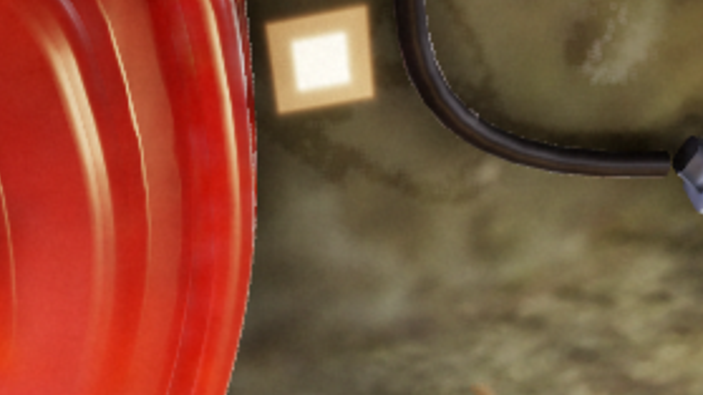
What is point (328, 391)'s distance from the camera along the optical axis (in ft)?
0.59

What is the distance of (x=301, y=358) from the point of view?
0.572ft

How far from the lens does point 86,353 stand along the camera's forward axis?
15.6cm

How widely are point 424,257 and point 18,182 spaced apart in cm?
7.3

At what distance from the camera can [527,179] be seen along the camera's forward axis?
0.524 ft

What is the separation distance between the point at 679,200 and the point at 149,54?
0.09m

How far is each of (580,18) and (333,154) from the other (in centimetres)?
4.2

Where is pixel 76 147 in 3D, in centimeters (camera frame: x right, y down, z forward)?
(-4.2, -0.8, 13.4)

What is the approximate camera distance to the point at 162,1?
126 millimetres

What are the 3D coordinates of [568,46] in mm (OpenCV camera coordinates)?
(32, -23, 147)

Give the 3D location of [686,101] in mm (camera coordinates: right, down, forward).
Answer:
(52, -15, 157)

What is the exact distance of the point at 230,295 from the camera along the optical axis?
14.9 centimetres

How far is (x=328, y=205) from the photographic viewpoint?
0.511 feet

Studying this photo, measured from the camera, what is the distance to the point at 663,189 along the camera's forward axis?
166 millimetres

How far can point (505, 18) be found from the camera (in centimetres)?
14.3
